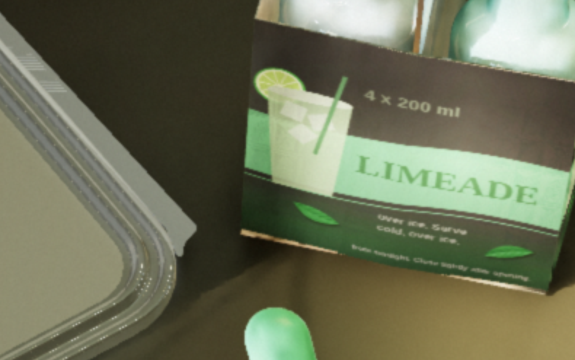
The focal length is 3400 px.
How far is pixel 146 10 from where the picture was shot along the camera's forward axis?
49.46 inches

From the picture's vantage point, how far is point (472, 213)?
115.6 cm

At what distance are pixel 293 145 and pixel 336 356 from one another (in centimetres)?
7.5

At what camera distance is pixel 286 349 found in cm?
107.0

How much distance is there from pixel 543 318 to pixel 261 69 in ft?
0.46

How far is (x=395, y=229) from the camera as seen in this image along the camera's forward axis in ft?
3.84

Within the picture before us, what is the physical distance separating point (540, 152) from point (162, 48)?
0.594 ft

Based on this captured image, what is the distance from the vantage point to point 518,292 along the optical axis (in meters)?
1.18

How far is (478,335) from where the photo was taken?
117.1 centimetres

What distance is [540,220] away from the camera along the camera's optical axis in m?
1.15

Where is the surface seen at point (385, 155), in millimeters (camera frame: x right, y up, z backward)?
(33, 8, -1141)

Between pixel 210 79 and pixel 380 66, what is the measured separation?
142 mm

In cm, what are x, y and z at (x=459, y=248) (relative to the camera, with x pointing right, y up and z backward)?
(5.9, -2.4, -117.2)

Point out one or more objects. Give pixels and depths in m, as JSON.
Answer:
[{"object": "plastic lid", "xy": [0, 319], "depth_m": 1.161}]

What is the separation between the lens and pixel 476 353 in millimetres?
1166
